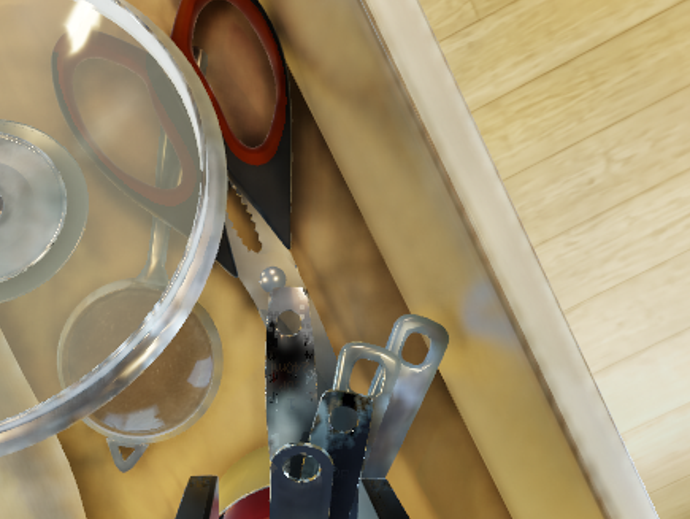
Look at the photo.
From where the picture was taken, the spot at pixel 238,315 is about 18.5 cm away.
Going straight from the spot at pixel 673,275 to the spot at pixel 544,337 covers 98.2 cm.
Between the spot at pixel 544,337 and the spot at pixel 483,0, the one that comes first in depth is the spot at pixel 544,337.
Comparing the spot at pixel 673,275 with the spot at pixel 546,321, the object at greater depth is the spot at pixel 673,275.
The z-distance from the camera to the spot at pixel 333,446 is 12.6 cm.
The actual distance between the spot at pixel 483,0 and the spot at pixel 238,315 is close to 87.1 cm.
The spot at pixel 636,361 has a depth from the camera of 92.7 cm.
